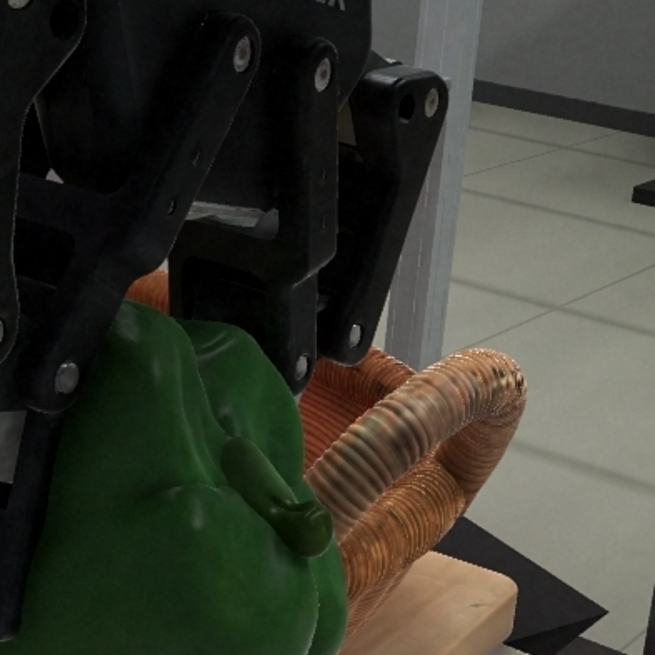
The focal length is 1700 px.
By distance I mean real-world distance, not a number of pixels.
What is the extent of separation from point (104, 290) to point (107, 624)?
0.05m

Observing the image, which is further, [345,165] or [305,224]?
[345,165]

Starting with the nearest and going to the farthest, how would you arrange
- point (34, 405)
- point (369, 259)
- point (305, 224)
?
point (34, 405), point (305, 224), point (369, 259)

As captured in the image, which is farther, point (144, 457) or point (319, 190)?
point (319, 190)

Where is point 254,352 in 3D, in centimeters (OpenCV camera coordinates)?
(-1.3, 0.4, 29.6)

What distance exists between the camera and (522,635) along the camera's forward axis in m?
1.20

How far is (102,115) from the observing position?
255mm

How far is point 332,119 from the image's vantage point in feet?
0.96

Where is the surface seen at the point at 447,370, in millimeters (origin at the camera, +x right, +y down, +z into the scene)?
(32, 11, 452)

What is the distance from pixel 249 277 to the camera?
31.8 centimetres

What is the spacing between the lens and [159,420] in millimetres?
255

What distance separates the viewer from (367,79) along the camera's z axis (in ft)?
1.05

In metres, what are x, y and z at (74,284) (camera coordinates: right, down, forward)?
(-0.038, -0.006, 0.251)

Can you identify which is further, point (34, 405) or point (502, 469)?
point (502, 469)

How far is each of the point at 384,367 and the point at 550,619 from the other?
2.212 ft

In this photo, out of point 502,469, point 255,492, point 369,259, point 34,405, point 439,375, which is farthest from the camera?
point 502,469

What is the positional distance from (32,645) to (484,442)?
258mm

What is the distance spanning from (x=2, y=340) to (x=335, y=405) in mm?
378

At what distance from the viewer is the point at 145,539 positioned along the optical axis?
251mm

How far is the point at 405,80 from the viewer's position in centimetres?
32.1

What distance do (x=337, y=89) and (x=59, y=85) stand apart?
53 millimetres

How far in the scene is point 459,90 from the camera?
2.25 meters

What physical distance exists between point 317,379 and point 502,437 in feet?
0.43
